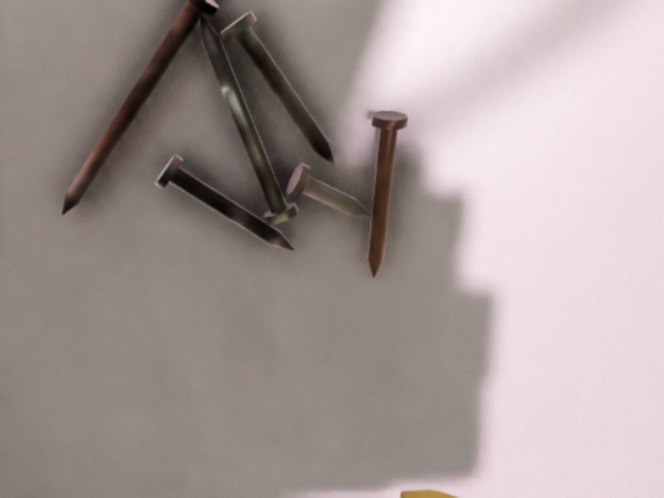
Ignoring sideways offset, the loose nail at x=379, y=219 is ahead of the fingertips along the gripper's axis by 1.5 inches.
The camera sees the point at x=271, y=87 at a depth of 4.1 inches.
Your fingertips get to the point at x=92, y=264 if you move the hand 1.5 inches to the left, 0.8 inches up and 1.7 inches forward.
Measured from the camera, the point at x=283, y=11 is 4.1 inches away.
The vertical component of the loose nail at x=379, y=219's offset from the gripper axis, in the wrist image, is 1.2 inches up.
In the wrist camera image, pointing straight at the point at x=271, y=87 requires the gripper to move up.
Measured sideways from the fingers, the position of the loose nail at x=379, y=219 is 0.5 inches to the right.
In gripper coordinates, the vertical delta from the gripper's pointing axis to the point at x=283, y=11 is 2.5 inches up.
